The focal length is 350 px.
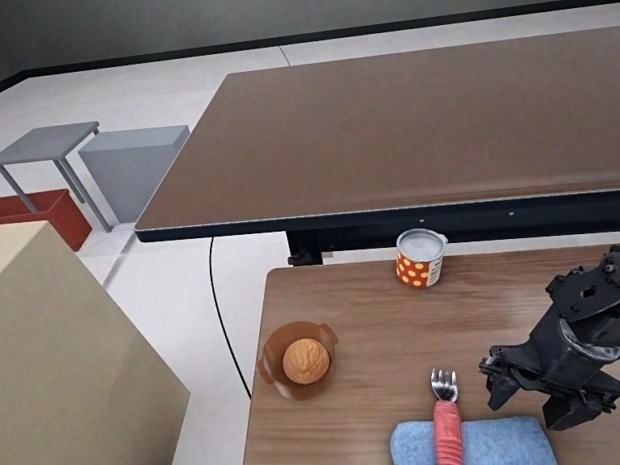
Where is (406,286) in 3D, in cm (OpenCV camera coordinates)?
(14.0, 7.9, 50.8)

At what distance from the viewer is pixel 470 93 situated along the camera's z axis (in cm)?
74.3

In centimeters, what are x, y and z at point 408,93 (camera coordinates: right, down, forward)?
(22.1, -31.1, 78.3)

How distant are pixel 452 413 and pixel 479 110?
560 millimetres

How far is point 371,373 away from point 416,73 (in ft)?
2.45

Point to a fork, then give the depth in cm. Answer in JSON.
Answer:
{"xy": [453, 441], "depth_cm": 32.8}

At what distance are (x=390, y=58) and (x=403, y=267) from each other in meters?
0.74

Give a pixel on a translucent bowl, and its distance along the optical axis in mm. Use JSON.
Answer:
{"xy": [287, 337], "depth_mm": 447}

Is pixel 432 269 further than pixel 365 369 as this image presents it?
Yes

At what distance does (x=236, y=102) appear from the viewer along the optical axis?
0.87 m

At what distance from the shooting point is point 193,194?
0.57 m

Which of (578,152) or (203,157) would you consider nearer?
(578,152)

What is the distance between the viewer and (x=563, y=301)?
250mm

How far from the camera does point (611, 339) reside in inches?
9.24

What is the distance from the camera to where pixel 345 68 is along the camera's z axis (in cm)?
97.3

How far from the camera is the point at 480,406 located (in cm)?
37.5

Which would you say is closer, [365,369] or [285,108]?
[365,369]

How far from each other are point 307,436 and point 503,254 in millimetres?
383

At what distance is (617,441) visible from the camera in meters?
0.34
